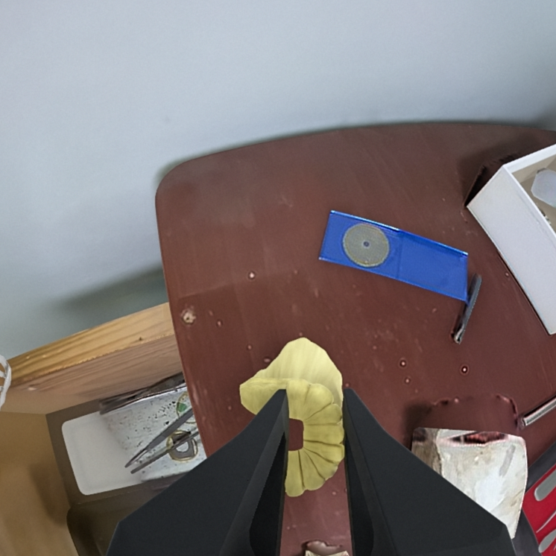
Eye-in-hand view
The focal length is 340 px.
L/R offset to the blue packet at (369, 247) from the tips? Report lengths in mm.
28 to the right
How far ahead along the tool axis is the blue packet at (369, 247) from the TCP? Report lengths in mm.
84
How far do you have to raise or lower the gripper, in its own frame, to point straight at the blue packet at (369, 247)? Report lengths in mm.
30 up
